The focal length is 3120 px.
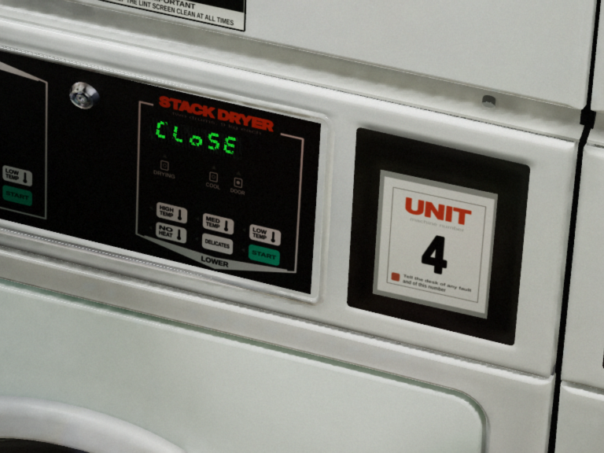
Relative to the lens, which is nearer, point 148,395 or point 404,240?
point 404,240

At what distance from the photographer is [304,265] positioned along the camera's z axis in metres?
2.105

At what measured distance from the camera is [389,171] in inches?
80.52

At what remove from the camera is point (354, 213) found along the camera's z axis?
6.795 ft

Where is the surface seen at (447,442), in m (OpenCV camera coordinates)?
(0.099, 0.147, 2.132)

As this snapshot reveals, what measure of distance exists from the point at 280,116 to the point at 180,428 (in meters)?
0.274

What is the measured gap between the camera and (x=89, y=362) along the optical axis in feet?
7.252

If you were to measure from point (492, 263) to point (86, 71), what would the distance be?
30.2 cm

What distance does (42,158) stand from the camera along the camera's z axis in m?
2.143

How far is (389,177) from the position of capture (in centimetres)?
204.7

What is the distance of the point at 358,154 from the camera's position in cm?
204.8

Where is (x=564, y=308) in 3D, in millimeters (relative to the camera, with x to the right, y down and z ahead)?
(173, 54, 2062)

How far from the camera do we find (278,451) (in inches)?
86.15

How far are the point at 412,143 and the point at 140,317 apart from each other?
266 mm

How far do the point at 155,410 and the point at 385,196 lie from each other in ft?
0.880

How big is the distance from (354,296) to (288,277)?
0.048 metres

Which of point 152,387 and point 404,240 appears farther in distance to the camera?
point 152,387

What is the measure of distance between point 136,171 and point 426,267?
8.31 inches

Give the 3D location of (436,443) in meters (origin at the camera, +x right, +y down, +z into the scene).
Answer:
(0.092, 0.148, 2.136)

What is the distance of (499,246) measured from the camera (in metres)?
2.042
